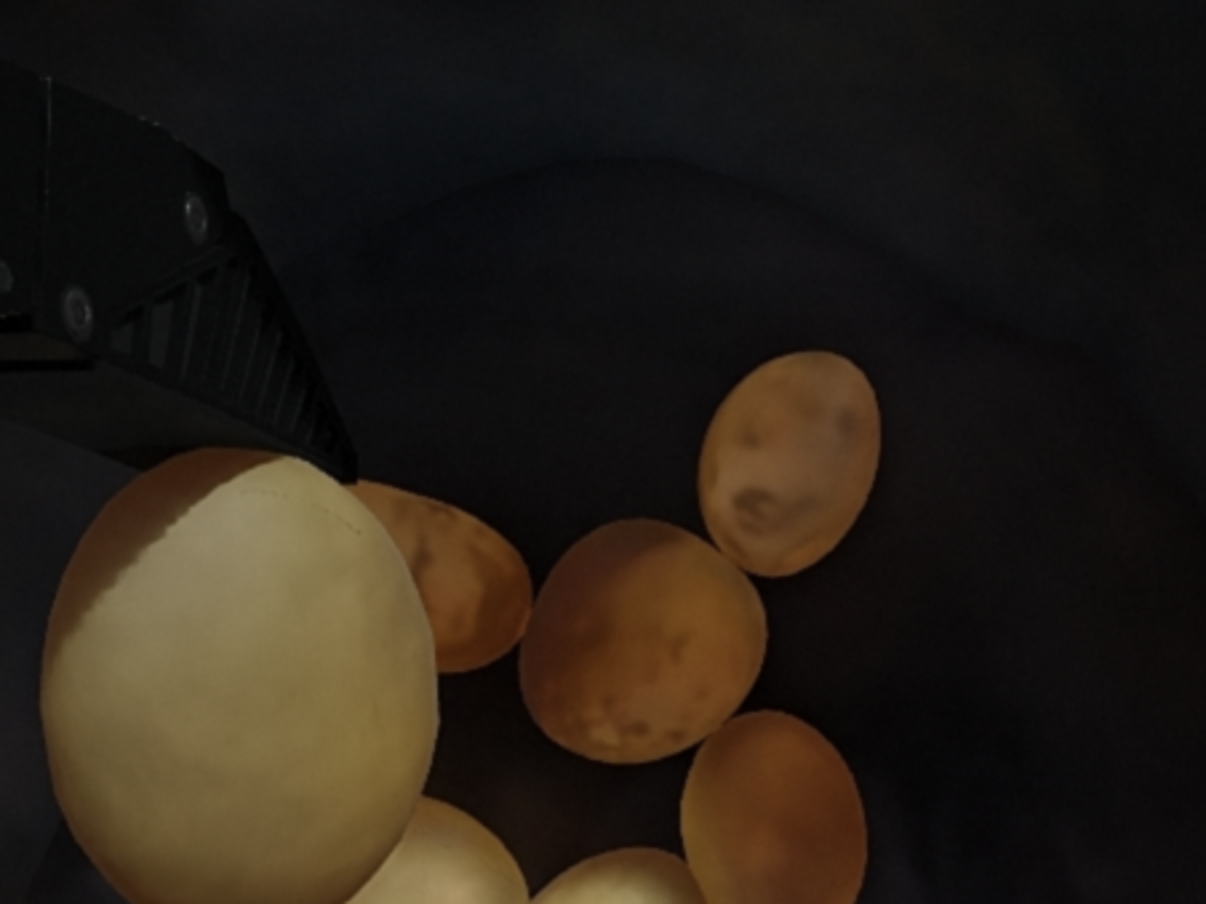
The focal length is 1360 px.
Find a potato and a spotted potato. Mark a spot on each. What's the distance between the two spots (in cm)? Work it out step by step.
Potato: at (174, 758), depth ≈ 17.1 cm
Spotted potato: at (777, 500), depth ≈ 28.6 cm
Gap across the image ≈ 8.9 cm
Depth gap = 28.6 - 17.1 = 11.5 cm
Distance = √(gap across the image² + depth gap²) = √(8.9² + 11.5²) = 14.5 cm
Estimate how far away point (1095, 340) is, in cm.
30.5
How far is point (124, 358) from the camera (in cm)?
13.8
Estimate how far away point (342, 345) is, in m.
0.332
